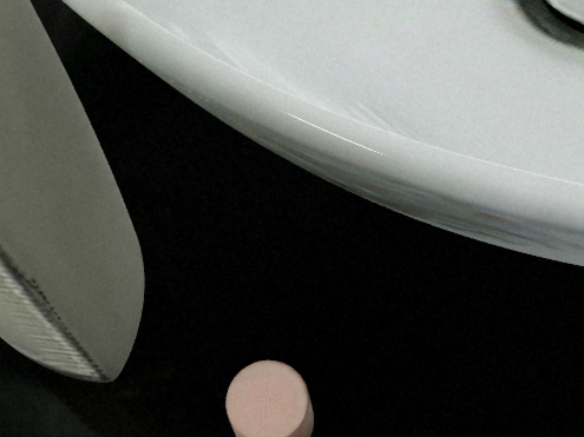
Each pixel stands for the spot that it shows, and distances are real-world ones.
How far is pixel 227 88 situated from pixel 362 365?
0.438 feet

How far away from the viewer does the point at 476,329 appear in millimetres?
243

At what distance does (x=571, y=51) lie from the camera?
26.7 centimetres

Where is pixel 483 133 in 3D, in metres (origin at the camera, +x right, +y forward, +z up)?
(0.059, 0.234, 0.026)

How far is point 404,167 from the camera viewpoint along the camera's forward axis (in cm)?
12.1

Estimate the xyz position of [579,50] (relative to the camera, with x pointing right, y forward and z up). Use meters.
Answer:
(0.102, 0.268, 0.060)

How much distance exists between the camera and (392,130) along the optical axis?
0.208 meters

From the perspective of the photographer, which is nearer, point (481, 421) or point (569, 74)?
point (481, 421)

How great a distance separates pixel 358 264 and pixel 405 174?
0.452ft

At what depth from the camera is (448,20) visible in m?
0.270

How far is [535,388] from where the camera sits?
0.232 metres

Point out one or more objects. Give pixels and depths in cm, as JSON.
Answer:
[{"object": "pink cap", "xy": [264, 417], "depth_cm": 21.3}]

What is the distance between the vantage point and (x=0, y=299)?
0.191 m

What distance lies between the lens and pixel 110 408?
23.8cm

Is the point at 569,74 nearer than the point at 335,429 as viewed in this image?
No

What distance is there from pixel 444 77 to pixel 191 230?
102 millimetres

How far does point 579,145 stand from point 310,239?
9.2 cm
